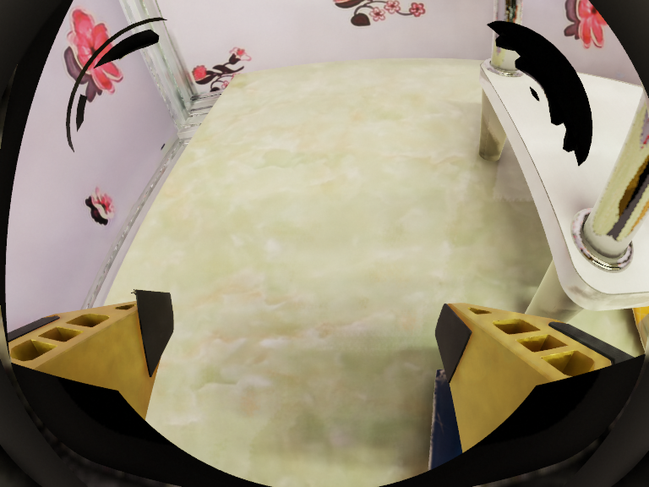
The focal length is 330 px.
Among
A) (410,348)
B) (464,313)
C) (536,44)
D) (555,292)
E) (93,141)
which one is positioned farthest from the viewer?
(93,141)

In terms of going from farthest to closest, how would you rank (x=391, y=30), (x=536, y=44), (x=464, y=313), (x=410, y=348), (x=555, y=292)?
1. (x=391, y=30)
2. (x=410, y=348)
3. (x=555, y=292)
4. (x=464, y=313)
5. (x=536, y=44)

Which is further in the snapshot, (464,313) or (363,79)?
(363,79)

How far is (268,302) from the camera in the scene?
20.0 centimetres

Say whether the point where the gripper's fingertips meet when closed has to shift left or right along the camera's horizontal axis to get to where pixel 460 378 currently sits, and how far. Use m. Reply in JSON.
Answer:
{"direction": "right", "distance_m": 0.048}

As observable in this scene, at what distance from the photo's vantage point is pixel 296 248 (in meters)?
0.222

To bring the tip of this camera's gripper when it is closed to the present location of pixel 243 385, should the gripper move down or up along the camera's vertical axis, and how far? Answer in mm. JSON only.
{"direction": "down", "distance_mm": 54}

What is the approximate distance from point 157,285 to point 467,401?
0.702 feet

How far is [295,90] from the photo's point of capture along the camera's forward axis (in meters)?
0.368

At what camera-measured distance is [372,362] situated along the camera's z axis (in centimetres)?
16.8

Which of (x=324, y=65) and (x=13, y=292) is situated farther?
(x=324, y=65)

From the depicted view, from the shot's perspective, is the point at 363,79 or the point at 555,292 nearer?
the point at 555,292

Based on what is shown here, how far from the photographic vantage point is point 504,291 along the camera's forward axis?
0.179 m

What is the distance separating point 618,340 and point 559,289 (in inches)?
3.71

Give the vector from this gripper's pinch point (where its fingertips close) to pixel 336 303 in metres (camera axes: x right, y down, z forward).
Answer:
(0.015, 0.011, 0.089)

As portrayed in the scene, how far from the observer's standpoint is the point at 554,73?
0.47 inches

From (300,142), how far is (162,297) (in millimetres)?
228

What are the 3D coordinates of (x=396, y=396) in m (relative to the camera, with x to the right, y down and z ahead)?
(0.037, 0.078, 0.154)

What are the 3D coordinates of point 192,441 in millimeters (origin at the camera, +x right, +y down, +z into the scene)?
(-72, 109, 150)

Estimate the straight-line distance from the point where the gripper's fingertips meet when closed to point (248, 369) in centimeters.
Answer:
9.1

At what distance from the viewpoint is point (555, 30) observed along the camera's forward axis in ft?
1.004

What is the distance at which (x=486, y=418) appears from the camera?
0.068 m

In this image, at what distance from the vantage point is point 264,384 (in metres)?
0.168

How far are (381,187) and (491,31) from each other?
30.6cm

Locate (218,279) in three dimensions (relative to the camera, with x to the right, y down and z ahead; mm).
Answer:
(-71, 24, 216)

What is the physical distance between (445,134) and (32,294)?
0.419 meters

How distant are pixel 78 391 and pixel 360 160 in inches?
10.66
